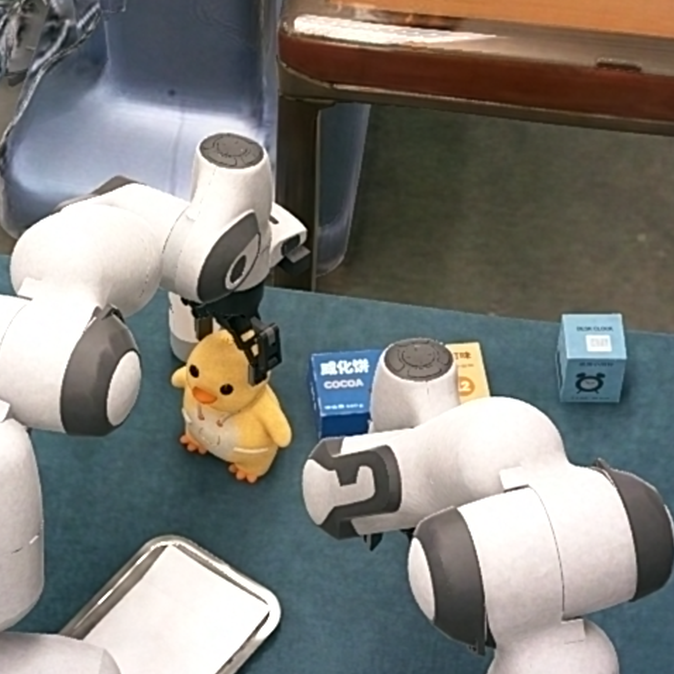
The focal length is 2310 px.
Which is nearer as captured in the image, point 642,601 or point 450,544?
point 450,544

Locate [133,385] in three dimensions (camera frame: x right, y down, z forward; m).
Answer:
(-0.179, 0.043, 2.031)

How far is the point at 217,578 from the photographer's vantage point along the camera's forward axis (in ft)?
8.69

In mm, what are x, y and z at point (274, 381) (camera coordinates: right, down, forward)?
(-78, 55, 2869)

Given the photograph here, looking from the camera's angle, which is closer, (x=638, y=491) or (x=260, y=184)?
(x=638, y=491)

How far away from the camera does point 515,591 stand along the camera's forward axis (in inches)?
72.15

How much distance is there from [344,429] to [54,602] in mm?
414

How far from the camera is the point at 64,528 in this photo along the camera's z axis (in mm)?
2712

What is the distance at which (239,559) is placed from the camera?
269.1cm

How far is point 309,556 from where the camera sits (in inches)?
106.20

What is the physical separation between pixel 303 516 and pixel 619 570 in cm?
92.5

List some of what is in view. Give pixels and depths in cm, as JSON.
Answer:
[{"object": "white rectangular sheet", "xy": [158, 633], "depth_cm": 261.4}, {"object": "yellow plush toy", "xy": [207, 372], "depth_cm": 263.5}, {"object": "small light blue box", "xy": [594, 372], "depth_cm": 282.1}, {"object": "steel tray", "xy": [158, 547], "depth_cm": 267.7}]

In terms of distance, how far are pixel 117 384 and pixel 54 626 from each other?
687 millimetres

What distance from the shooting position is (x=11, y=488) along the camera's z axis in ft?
6.56

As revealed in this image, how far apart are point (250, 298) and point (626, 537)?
0.80 metres

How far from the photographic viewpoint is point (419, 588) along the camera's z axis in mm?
1854

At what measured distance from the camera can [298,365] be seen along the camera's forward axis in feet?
9.47

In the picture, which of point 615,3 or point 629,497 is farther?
point 615,3
